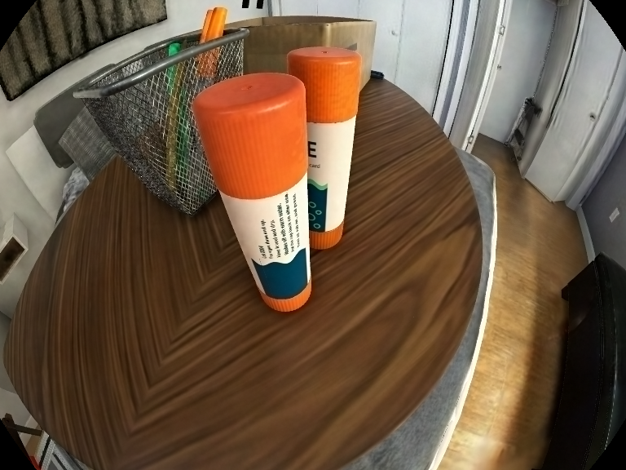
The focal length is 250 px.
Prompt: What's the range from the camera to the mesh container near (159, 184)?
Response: About 5.5 inches

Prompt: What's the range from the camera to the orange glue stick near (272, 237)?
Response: About 2.9 inches

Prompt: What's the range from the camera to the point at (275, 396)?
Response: About 3.8 inches

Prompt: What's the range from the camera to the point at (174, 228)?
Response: About 6.3 inches

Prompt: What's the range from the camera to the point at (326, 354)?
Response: About 4.4 inches

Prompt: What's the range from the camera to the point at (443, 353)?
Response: About 4.2 inches

